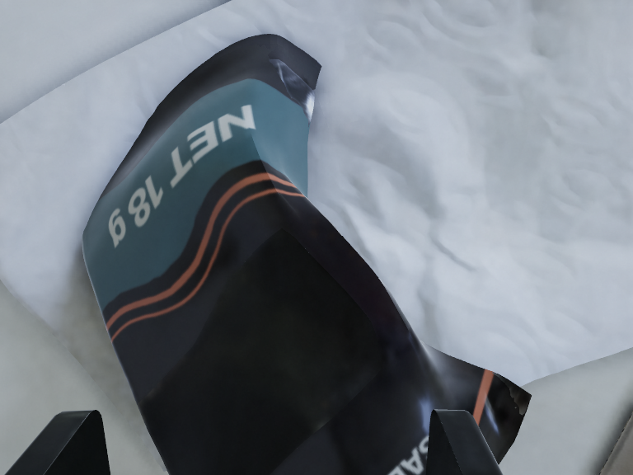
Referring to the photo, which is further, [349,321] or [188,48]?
[188,48]

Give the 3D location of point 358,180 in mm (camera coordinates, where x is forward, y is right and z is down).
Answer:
(208, 17, -23)

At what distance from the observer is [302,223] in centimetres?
13.9

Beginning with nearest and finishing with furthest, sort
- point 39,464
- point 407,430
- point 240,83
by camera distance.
point 39,464, point 407,430, point 240,83

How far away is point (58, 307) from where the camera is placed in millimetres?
209

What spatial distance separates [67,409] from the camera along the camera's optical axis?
259 mm

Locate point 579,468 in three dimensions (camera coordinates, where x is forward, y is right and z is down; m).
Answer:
(0.256, 0.131, 0.115)

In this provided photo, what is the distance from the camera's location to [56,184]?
0.628ft

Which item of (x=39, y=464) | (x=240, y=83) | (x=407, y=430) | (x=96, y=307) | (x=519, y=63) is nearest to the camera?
(x=39, y=464)

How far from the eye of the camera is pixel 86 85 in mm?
183

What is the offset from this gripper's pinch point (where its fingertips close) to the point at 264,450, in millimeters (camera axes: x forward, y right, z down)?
(46, -5, 22)

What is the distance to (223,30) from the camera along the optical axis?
0.595 ft

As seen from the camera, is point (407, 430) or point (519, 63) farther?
point (519, 63)

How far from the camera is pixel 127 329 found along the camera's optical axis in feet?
0.576

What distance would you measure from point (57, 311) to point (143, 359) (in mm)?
62

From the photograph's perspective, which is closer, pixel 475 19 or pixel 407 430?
pixel 407 430

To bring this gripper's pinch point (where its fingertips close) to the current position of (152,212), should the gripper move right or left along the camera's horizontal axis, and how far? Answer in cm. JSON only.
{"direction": "left", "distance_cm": 4.4}

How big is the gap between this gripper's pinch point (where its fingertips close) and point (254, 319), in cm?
5.6

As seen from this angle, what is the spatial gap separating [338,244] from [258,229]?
2.4 centimetres

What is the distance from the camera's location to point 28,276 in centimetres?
20.0

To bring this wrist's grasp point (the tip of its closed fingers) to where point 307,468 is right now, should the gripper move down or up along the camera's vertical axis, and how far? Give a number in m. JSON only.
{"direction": "down", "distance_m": 0.023}

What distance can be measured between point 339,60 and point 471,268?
9.7 centimetres

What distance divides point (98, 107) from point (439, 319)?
15.3cm

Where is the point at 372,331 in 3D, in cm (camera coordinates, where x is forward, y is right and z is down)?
(13.3, 1.5, 2.4)

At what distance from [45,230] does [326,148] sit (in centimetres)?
11.2

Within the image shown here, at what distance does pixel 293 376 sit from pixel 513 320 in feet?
0.358

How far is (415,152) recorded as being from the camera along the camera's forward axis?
200 millimetres
